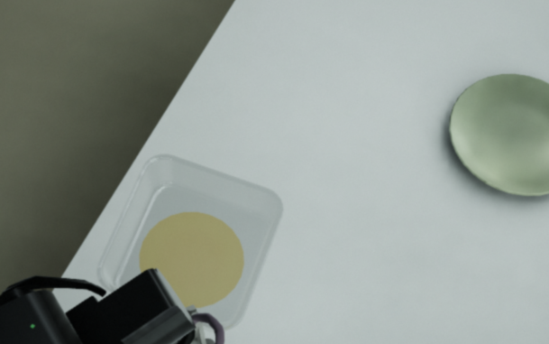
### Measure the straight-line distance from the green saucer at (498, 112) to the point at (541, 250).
0.18 m

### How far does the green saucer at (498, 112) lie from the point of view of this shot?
1.48 m

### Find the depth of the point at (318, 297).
1.35 m

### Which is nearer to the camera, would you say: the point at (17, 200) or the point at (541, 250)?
the point at (541, 250)

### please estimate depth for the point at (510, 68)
1.51 m

